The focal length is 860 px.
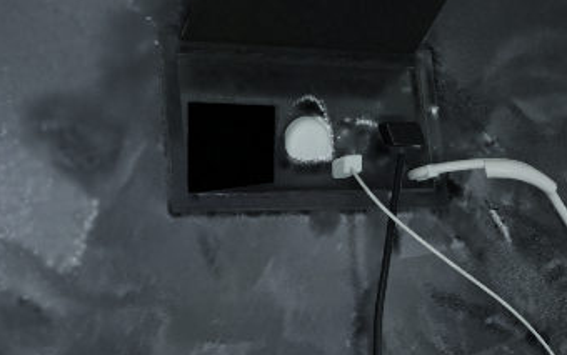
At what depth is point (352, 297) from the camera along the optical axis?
62.6 cm

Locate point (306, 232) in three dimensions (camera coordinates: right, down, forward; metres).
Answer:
(0.016, 0.040, 0.621)

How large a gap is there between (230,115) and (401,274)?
17.6cm

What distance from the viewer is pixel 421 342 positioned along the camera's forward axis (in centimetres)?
64.3

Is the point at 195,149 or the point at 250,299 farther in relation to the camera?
the point at 195,149

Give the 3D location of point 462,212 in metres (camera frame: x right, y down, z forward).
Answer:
(0.140, 0.028, 0.683)

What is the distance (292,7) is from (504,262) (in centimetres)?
26.3

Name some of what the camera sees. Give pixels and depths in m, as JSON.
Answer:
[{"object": "dark outlet hatch lid", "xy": [259, 7], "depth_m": 0.604}]

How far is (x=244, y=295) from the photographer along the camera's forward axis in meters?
0.591

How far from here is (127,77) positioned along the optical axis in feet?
1.927

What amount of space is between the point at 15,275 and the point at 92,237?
0.054 m

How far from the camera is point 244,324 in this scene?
586 mm

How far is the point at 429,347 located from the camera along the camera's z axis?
2.116ft

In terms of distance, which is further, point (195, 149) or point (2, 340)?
point (195, 149)

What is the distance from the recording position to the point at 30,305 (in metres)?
0.529

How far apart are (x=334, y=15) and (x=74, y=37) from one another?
0.186 metres

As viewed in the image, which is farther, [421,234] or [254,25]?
[421,234]

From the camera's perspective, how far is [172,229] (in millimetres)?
579
